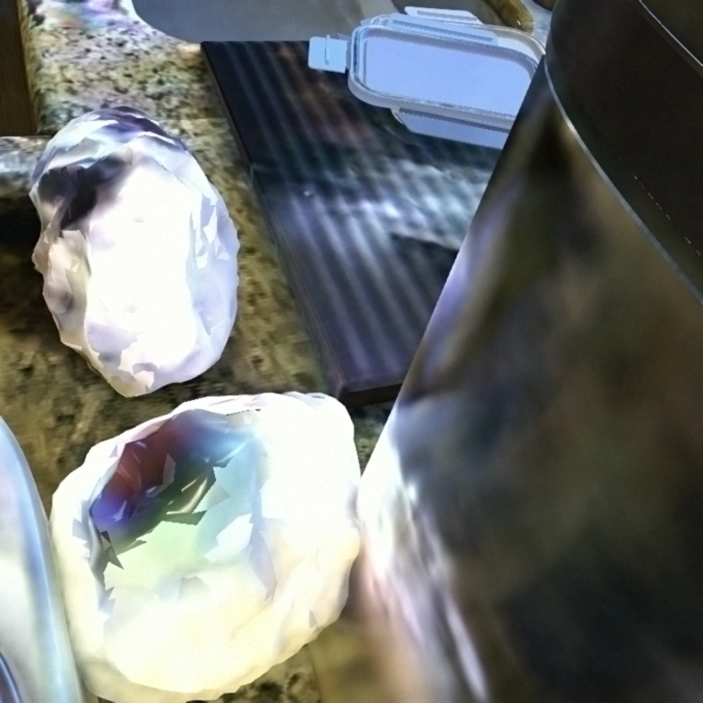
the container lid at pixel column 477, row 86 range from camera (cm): 63.6
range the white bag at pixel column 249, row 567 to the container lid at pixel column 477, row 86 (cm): 53.4
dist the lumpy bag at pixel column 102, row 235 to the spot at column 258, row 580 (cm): 18.9
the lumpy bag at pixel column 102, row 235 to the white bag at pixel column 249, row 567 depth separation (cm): 12.1
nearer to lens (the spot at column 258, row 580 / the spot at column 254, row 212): spot at column 258, row 580
